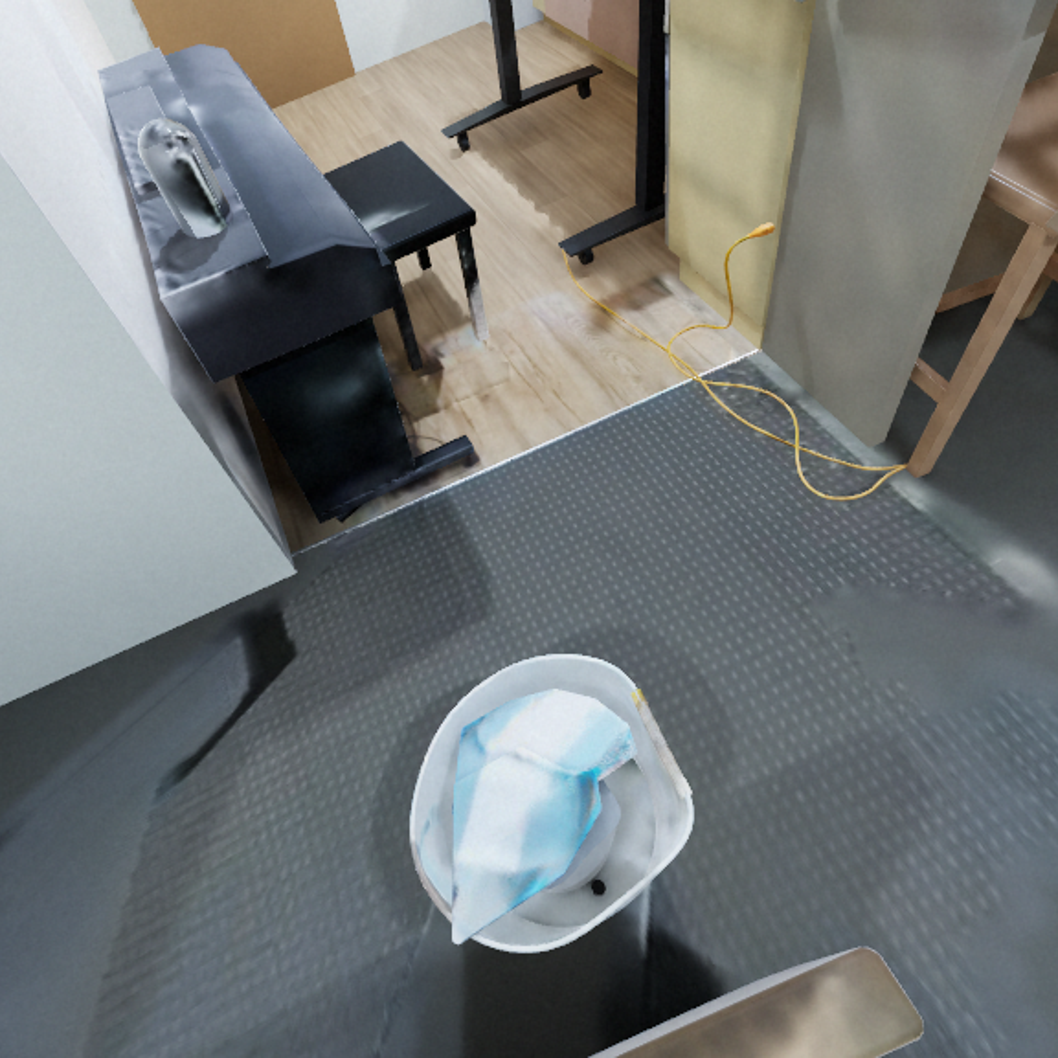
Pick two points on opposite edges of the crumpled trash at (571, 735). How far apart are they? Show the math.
Real span ≈ 26.8 cm
Edges: (461, 735), (631, 735)
Apparent span = 631 - 461 = 170 px
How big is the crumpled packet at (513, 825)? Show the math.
Real span ≈ 24.9 cm
Edges: (451, 867), (593, 773)
Apparent span = sqrt((593 - 451)^2 + (867 - 773)^2) = 170 px
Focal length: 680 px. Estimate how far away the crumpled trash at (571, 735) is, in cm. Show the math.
Depth = focal length * real span / apparent span = 680 * 26.8 / 170 = 107.2 cm
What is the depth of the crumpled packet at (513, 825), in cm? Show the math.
Depth = focal length * real span / apparent span = 680 * 24.9 / 170 = 99.6 cm
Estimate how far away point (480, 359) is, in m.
2.088
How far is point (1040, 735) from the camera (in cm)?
120.8
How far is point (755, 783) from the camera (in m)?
1.258
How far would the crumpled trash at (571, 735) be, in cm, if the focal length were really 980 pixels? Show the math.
Depth = focal length * real span / apparent span = 980 * 26.8 / 170 = 154.5 cm
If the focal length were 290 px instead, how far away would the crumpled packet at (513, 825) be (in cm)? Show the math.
Depth = focal length * real span / apparent span = 290 * 24.9 / 170 = 42.5 cm
